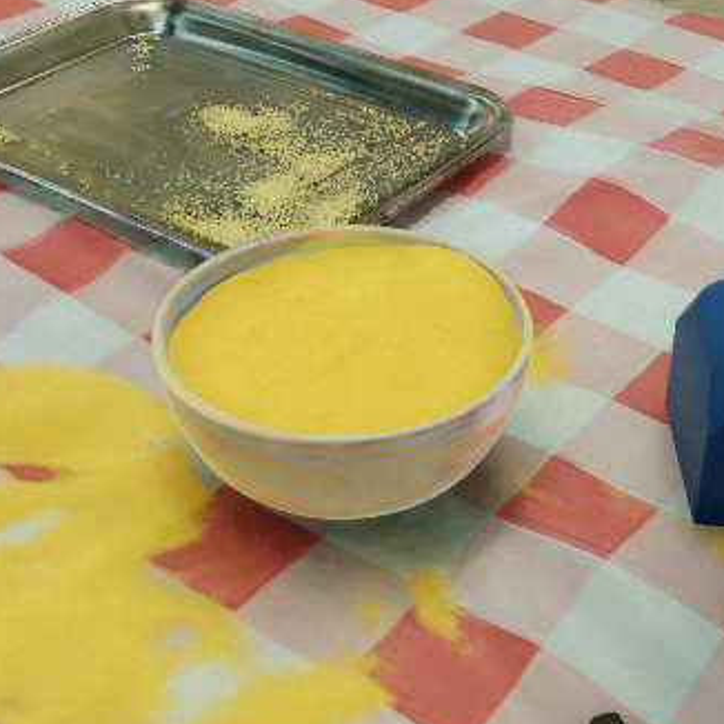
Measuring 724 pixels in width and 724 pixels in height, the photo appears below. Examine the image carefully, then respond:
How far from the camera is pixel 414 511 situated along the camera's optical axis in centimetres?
43.6

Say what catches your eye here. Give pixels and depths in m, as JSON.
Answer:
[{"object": "silver metal tray", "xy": [354, 167], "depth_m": 0.615}]

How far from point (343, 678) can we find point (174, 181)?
283 millimetres

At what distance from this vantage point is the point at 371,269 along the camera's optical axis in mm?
464

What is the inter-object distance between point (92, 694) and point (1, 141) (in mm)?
326

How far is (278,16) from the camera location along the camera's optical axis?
2.477 feet

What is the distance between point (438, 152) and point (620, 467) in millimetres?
219

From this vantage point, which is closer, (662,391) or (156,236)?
(662,391)

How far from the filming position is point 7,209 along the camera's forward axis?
577 millimetres

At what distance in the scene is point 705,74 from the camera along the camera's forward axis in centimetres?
69.6

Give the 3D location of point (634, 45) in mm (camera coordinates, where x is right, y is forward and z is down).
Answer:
(143, 724, -166)

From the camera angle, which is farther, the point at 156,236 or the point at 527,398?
the point at 156,236

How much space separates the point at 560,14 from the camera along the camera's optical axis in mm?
758

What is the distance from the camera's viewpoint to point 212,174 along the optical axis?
61.1cm

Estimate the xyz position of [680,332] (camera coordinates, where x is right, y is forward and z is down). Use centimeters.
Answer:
(10.3, 45.3, -1.0)

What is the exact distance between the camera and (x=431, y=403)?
16.21 inches

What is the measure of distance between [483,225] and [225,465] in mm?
203

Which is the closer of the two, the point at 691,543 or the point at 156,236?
the point at 691,543
